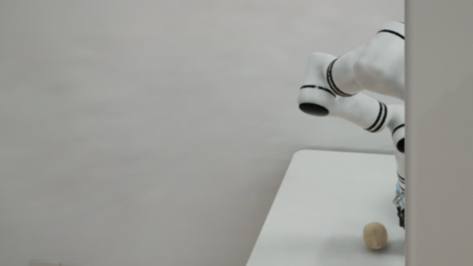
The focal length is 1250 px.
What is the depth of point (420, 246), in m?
1.91
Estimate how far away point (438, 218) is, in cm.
187.6
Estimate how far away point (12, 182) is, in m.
3.30
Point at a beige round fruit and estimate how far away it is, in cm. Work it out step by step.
Location: (375, 240)
Opposite edges: (375, 222), (375, 248)
Size in the image = 248 - 222 = 26 px
Physical size ≈ 5.6 cm
Distance = focal length * physical size / size in the image = 1250 * 5.6 / 26 = 269.2 cm
